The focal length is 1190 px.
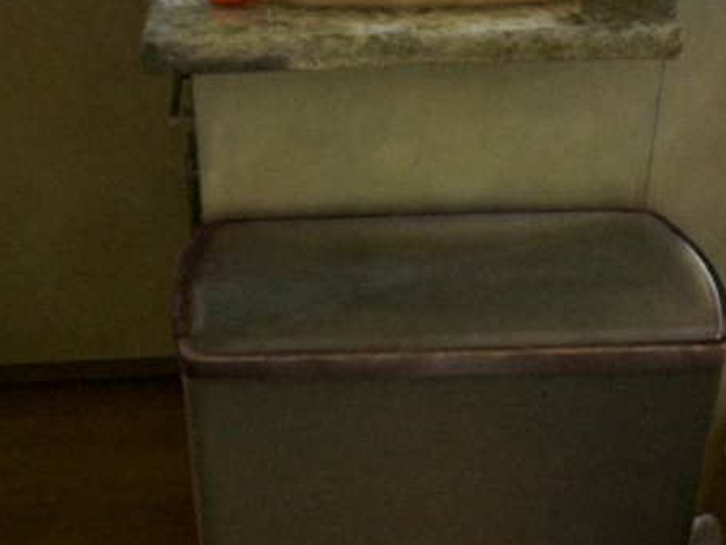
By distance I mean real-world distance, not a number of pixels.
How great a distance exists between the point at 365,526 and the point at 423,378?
0.565 feet

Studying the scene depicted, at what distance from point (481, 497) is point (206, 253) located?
0.342m

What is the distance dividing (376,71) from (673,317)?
356 mm

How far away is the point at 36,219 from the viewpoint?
5.973ft

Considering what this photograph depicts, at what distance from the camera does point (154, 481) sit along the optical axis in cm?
185.2

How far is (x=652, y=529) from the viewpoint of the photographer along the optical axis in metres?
1.109

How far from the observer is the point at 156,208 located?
1829 mm

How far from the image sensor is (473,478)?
1065 mm

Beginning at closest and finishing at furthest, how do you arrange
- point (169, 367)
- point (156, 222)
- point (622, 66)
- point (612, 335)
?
point (612, 335)
point (622, 66)
point (156, 222)
point (169, 367)

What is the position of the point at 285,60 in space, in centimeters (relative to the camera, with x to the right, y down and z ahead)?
(-7.1, -19.2, 108.0)

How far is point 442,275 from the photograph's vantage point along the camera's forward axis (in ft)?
3.573

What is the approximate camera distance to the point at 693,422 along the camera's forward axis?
3.430ft

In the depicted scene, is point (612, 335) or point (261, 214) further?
point (261, 214)

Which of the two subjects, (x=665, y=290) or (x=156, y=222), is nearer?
(x=665, y=290)

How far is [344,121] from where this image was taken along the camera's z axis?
115.1 cm

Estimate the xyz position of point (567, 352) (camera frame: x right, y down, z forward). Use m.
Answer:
(0.171, 0.067, 0.996)

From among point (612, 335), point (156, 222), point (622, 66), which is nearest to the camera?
point (612, 335)

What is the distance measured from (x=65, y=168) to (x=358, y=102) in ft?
2.554

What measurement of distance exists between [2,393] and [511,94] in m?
1.240

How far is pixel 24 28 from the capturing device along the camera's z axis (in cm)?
166.8

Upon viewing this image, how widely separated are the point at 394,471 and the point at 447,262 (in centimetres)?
19.9

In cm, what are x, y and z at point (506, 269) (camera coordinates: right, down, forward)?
(13.2, -0.3, 109.9)

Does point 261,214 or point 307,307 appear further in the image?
point 261,214
